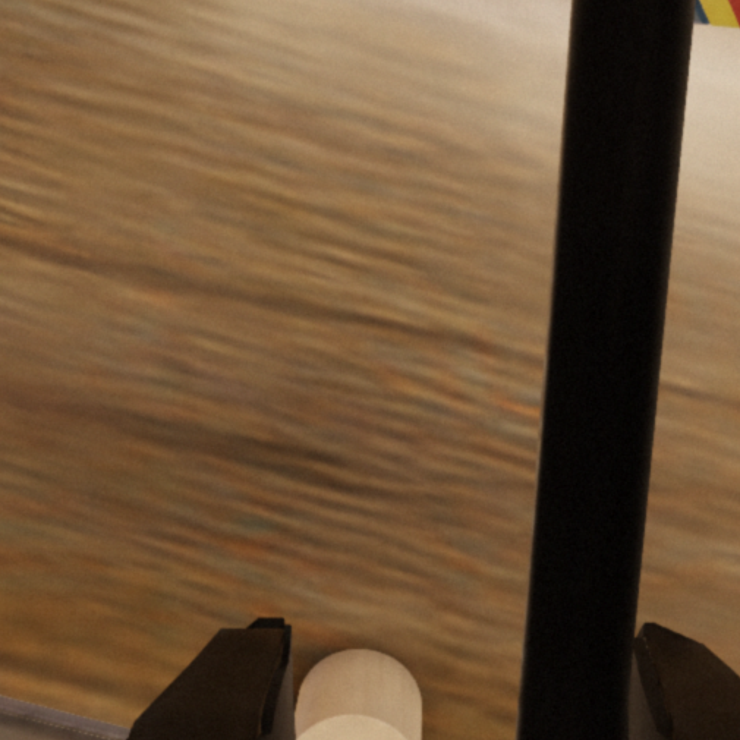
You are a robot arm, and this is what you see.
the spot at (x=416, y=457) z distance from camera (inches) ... 11.4
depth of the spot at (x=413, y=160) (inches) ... 10.7
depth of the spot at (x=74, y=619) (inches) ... 11.9
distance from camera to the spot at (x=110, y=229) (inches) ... 11.0
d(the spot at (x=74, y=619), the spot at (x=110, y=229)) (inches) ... 3.6
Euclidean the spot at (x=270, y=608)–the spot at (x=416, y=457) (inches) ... 2.0
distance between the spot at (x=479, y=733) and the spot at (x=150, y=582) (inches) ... 3.3
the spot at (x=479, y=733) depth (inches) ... 12.1
